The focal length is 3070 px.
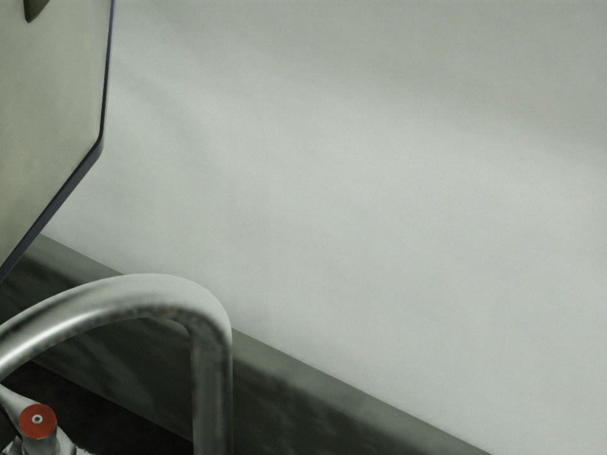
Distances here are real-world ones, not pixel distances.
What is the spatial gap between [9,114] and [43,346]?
12.5 centimetres

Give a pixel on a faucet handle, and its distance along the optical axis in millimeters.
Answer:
(21, 411), 1482 millimeters

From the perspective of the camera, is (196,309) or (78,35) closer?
(78,35)

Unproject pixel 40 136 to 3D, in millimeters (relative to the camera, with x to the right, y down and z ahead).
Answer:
(-102, -35, 1191)

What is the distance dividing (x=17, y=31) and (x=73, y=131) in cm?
10.1

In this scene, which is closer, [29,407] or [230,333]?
[230,333]

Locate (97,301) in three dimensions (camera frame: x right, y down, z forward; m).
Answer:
(-0.083, 0.030, 1.242)

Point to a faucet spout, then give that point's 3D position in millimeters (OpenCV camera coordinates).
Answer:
(41, 316), at (-106, 36, 1236)

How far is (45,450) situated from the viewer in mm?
1486

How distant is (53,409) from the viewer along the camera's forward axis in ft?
5.113

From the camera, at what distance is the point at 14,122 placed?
1161 mm

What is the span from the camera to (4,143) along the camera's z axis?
3.811ft

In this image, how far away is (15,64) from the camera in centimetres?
113.8

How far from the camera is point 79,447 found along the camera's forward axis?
1.518 meters

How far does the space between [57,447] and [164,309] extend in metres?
0.254

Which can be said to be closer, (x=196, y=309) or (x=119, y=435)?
(x=196, y=309)

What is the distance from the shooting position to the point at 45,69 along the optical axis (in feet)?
3.823

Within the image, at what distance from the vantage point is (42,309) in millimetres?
1238

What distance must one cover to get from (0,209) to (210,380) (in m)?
0.177
